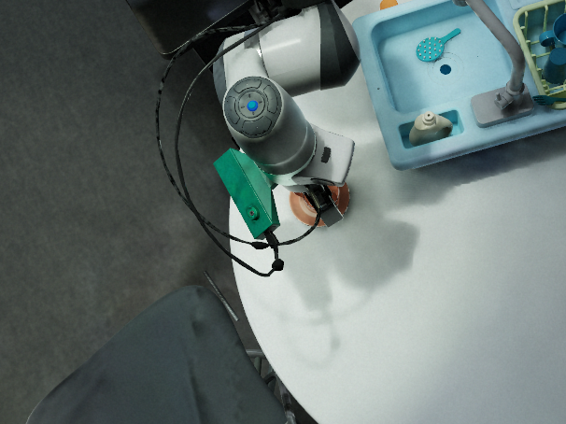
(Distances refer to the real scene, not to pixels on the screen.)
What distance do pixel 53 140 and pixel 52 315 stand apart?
60.9 centimetres

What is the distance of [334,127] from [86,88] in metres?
1.64

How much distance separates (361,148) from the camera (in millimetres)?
1305

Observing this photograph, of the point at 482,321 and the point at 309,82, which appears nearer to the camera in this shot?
the point at 309,82

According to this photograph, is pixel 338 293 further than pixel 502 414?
Yes

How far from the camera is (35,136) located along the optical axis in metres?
2.72

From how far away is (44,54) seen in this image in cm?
282.2

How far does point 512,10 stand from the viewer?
1215mm

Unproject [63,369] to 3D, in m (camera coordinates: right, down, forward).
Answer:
(-0.679, 0.488, 2.440)

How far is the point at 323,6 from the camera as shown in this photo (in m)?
0.93

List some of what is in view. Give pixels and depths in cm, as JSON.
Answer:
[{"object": "cream detergent bottle", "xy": [433, 122], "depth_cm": 114.1}, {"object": "teal utensil", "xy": [428, 45], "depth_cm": 128.6}, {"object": "blue cup", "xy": [556, 71], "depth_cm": 119.1}]

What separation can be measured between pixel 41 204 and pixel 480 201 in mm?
1792

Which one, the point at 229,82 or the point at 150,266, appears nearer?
the point at 229,82

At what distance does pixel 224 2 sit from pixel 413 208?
1.752ft

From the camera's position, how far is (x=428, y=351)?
1.18 m

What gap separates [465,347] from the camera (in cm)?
117.2

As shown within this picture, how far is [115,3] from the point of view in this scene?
9.273 feet

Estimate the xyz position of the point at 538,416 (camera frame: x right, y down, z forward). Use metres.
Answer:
(0.365, 0.292, 1.123)
